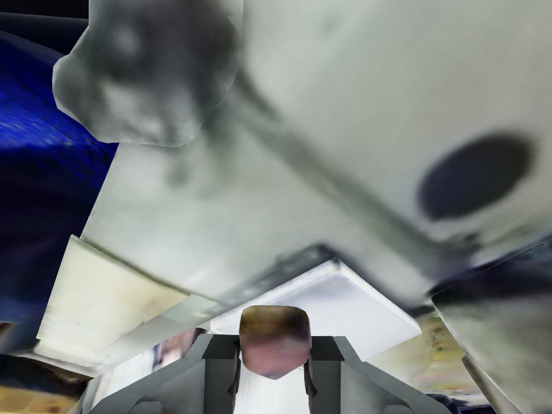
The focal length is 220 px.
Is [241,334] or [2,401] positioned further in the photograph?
[2,401]

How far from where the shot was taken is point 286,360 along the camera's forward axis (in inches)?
2.94

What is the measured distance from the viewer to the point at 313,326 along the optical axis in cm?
12.0

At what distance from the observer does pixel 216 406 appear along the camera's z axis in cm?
6.3

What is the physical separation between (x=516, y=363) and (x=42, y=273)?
0.309 metres

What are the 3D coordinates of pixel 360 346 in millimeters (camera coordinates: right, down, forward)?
(54, 88, 139)

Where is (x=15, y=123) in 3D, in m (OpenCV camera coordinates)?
(-0.205, -0.065, 0.175)

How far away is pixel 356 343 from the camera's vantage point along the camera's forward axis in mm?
136

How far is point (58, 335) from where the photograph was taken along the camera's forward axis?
0.154 metres

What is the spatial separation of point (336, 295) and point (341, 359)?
1.36 inches

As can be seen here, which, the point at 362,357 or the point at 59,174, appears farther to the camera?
the point at 59,174

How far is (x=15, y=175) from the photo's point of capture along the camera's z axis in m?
0.159

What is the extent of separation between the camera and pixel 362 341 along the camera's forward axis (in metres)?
0.134

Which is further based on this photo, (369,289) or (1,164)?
(1,164)

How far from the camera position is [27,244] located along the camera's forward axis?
0.578 feet

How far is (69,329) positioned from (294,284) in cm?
16.0

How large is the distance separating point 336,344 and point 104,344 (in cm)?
18.3
